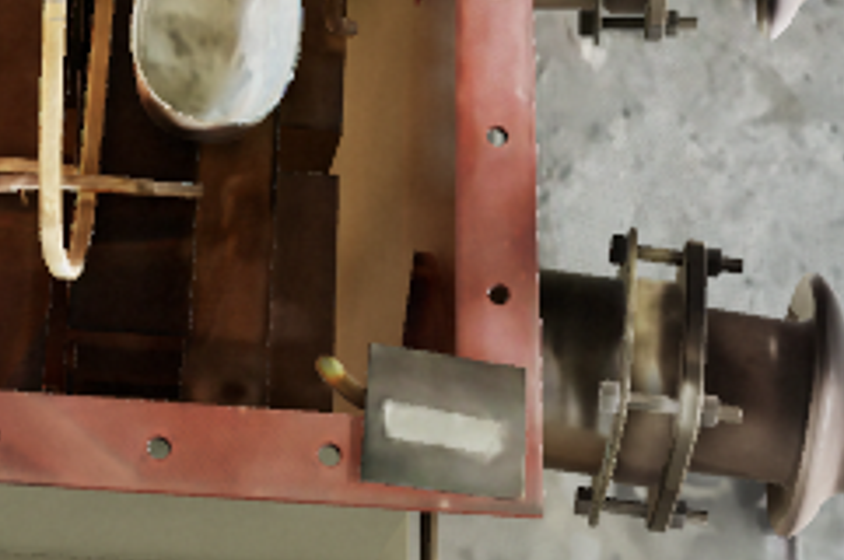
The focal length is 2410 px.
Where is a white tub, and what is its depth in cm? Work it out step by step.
Position in the image: (236, 57)
Edge pixels: (133, 26), (300, 26)
Span in the image = 300 − 133 = 167 px
Actual span ≈ 8.6 cm
Depth = focal length × actual span / span in the image = 2410 × 8.6 / 167 = 124.1 cm
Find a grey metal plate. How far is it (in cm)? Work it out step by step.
Position in the image: (425, 393)
Edge pixels: (364, 412), (525, 432)
Span in the image = √((525 − 364)² + (432 − 412)²) = 162 px
Actual span ≈ 7.4 cm
Depth = focal length × actual span / span in the image = 2410 × 7.4 / 162 = 110.1 cm
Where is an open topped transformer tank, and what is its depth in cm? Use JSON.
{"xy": [148, 323], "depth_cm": 118.5}
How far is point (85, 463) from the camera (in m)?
1.058
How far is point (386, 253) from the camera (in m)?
1.326
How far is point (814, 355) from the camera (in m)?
1.147
